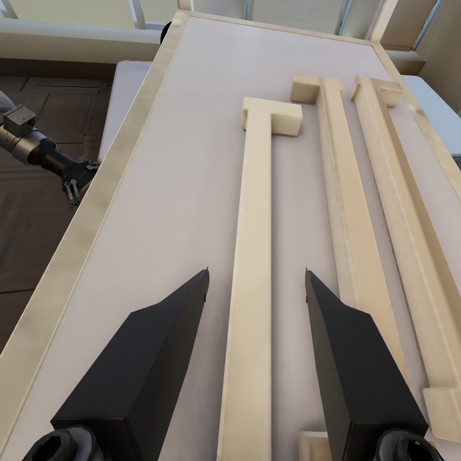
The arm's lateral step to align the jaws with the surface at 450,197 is 13.4 cm right.
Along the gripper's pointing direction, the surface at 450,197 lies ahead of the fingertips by 8.5 cm.
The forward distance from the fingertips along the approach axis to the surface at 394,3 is 28.9 cm.
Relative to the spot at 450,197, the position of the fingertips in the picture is lower.
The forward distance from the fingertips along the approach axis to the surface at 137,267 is 1.7 cm.
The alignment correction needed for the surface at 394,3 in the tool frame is 15.4 cm right and 18.3 cm up.
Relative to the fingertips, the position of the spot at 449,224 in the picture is higher.
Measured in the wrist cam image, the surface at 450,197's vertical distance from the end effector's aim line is 0.7 cm up.
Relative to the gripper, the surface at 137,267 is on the left.
